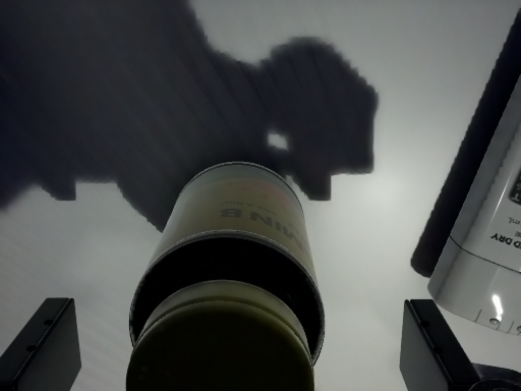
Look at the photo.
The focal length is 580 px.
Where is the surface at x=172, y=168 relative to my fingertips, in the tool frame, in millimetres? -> The fingertips will meet the surface at x=172, y=168 after a gripper-frame move of 28 mm left, 24 mm up and 64 mm forward.
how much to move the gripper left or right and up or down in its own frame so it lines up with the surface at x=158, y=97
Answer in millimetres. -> To line the gripper up with the surface at x=158, y=97 in its own frame, it should move 32 mm left and 51 mm up.
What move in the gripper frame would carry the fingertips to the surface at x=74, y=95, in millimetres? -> It's 62 mm left, 52 mm up and 64 mm forward in the gripper's frame.
